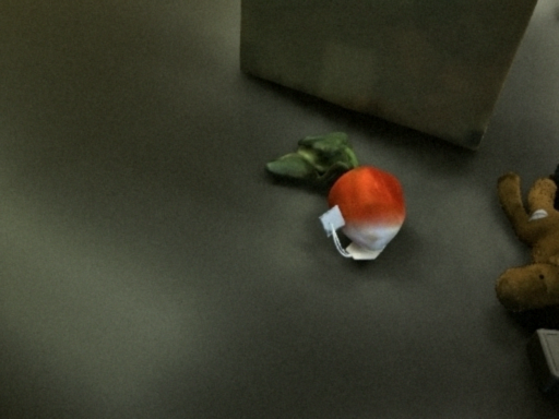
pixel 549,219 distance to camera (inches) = 24.0
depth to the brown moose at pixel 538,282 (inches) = 21.3
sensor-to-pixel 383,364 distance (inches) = 20.5
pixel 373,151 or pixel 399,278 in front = pixel 399,278
